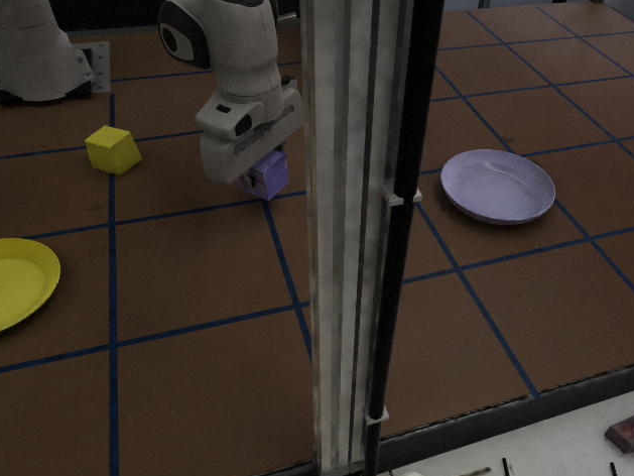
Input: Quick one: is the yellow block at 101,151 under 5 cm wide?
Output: No
